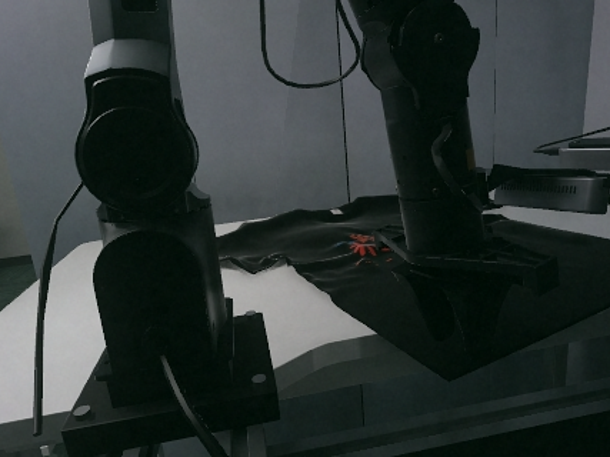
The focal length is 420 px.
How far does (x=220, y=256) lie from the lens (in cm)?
69.4

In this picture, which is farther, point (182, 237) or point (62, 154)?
point (62, 154)

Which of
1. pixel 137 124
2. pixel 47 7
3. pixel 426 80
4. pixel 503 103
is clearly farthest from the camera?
pixel 503 103

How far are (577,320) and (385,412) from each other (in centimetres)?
99.0

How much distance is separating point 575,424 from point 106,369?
0.29 metres

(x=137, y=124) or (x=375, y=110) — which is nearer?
(x=137, y=124)

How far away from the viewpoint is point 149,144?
0.730 ft

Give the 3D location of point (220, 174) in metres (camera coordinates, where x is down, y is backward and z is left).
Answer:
(-0.129, -1.007, 0.204)

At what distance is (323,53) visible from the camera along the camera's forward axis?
1.02 meters

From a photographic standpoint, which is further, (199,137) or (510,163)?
(510,163)

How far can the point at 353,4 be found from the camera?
277 mm

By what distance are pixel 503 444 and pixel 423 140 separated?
7.66 inches

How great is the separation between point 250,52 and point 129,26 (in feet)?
2.61

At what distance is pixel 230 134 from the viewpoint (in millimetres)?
995

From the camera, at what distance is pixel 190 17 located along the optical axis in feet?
3.04

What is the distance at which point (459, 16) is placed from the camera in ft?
0.85

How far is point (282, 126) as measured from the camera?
3.342ft

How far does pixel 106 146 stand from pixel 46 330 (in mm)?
379

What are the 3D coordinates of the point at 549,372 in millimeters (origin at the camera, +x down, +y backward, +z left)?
(383, -1135, -651)

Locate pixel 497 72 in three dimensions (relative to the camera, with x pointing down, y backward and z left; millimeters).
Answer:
(-400, -1085, -493)

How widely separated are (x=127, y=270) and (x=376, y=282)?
0.37 meters

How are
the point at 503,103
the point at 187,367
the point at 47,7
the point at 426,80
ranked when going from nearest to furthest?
1. the point at 187,367
2. the point at 426,80
3. the point at 47,7
4. the point at 503,103

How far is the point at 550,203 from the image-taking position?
1.023ft
